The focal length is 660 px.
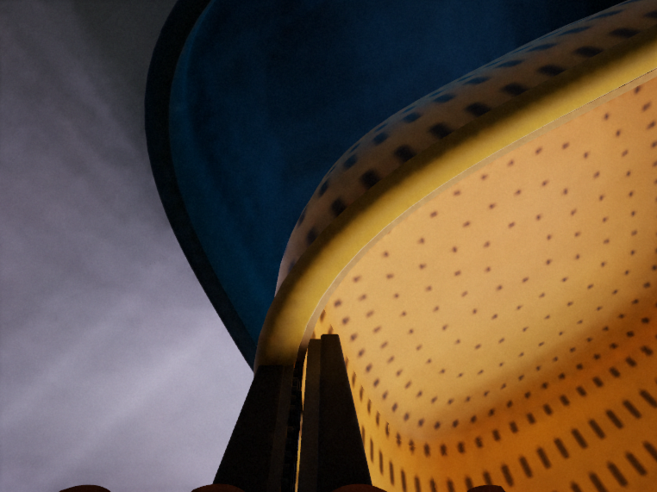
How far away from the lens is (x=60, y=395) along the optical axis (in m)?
0.371

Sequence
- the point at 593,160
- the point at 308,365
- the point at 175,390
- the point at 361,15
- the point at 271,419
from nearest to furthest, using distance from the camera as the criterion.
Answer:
the point at 271,419, the point at 308,365, the point at 593,160, the point at 361,15, the point at 175,390

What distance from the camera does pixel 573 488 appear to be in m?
0.290

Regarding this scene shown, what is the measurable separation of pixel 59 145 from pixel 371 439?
19.3 centimetres

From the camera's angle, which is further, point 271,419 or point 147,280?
point 147,280

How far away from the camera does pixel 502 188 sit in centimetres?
25.1

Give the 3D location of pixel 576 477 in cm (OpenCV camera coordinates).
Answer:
(11.0, 10.3, 29.2)

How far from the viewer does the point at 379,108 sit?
34.5 centimetres

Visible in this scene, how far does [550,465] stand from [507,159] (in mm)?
144

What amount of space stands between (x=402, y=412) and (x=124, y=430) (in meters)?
0.192

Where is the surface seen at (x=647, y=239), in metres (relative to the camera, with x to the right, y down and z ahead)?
(0.139, -0.003, 0.289)

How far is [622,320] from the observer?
0.308 metres

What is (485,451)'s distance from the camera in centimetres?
30.2

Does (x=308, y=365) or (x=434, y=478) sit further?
(x=434, y=478)

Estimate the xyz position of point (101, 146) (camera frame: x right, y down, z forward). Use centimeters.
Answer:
(-10.8, -4.7, 31.2)

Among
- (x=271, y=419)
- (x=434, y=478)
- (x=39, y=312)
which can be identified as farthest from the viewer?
(x=39, y=312)

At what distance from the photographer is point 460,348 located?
28.6 cm

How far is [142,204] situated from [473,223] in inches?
6.66

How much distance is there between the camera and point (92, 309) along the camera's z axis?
351 millimetres

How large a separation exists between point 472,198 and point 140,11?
167 millimetres

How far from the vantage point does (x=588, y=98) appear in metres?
0.132

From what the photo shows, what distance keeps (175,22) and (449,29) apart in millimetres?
176

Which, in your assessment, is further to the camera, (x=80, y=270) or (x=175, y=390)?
(x=175, y=390)
